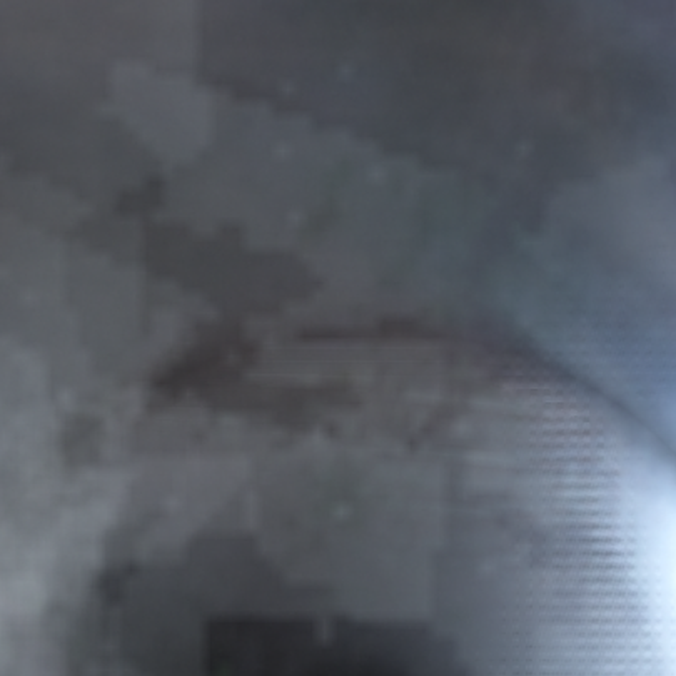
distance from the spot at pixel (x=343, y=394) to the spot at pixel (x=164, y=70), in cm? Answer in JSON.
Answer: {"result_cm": 3.2}
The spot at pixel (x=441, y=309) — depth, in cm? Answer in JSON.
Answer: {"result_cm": 9.0}
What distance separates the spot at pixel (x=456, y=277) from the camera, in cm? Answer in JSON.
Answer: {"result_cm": 9.0}
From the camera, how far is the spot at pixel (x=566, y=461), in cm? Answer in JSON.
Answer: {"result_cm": 9.0}
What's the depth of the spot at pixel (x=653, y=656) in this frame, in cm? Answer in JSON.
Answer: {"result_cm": 9.2}
